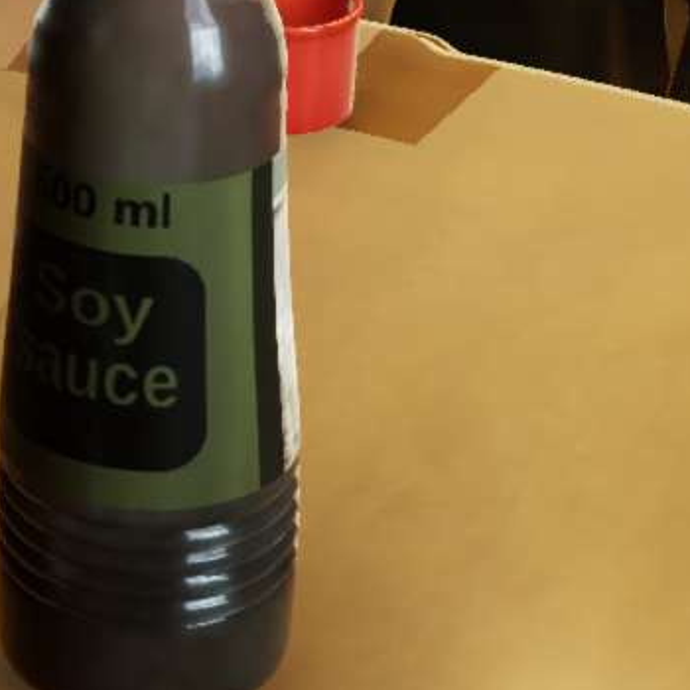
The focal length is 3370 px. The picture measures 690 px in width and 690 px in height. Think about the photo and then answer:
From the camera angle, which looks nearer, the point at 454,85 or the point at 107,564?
the point at 107,564

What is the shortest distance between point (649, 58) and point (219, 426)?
1.343 m

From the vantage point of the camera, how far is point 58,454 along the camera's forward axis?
72.4 cm

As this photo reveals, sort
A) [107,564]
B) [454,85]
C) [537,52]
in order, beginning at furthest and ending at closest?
[537,52]
[454,85]
[107,564]

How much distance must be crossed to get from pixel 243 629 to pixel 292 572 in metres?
0.023

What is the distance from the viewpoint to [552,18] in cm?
195.8

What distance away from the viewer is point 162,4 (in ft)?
2.237

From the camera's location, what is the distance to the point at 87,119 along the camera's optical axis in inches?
27.17

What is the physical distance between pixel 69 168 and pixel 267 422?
0.075 metres

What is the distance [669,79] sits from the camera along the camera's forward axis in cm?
206.0

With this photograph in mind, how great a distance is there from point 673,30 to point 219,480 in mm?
1351

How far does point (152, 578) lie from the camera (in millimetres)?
734

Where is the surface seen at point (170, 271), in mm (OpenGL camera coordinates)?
(-36, 15, -701)

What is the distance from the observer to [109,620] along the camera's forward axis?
738mm

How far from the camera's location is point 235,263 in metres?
0.707

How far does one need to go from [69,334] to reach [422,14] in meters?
1.266

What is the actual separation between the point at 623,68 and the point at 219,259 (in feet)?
4.406

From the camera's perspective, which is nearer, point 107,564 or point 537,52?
point 107,564

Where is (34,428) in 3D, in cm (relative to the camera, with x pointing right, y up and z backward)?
(-6.7, -1.8, -72.6)

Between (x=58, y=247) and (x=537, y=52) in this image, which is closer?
(x=58, y=247)

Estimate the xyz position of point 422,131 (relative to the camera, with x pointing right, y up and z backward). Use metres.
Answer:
(0.024, 0.066, -1.045)

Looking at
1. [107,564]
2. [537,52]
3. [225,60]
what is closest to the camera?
[225,60]

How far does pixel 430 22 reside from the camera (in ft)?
6.430
